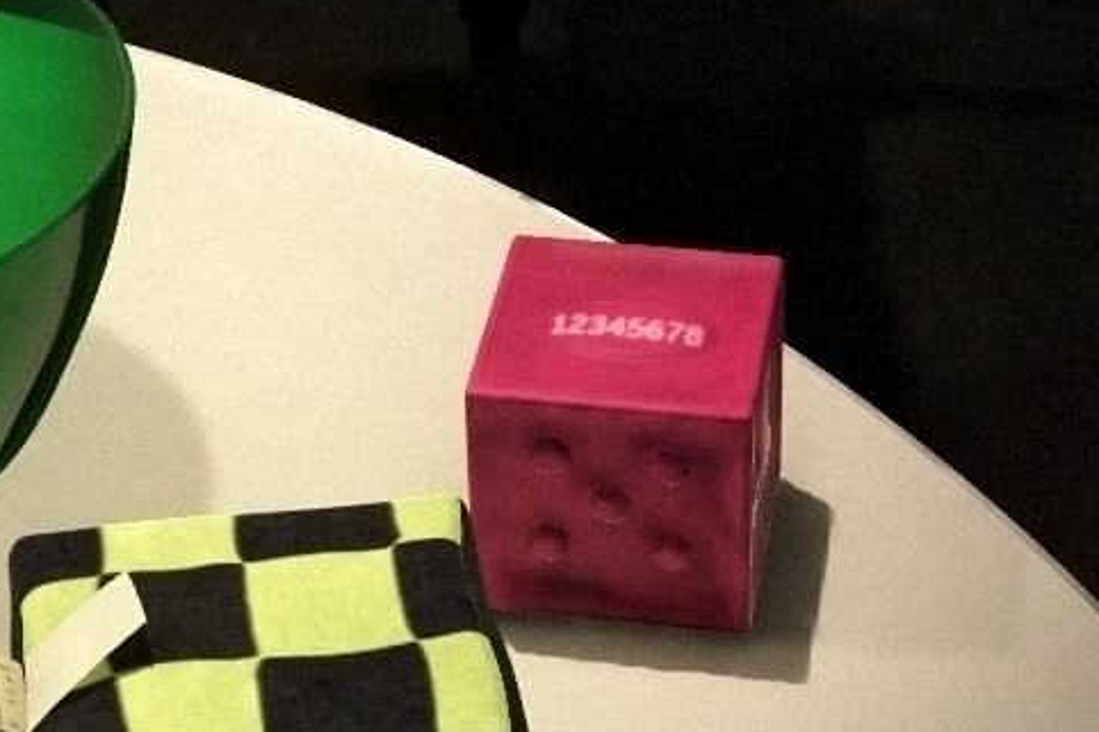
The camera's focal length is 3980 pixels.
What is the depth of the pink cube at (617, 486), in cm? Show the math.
Physical span ≈ 7.4 cm
Edges: (606, 619), (639, 244)
Span in pixels = √((639 - 606)² + (619 - 244)²) = 376 px
Distance from the camera = focal length · physical span / span in pixels = 3980 · 7.4 / 376 = 78.3 cm
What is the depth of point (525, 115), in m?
2.291
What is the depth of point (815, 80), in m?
2.301
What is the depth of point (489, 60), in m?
2.276
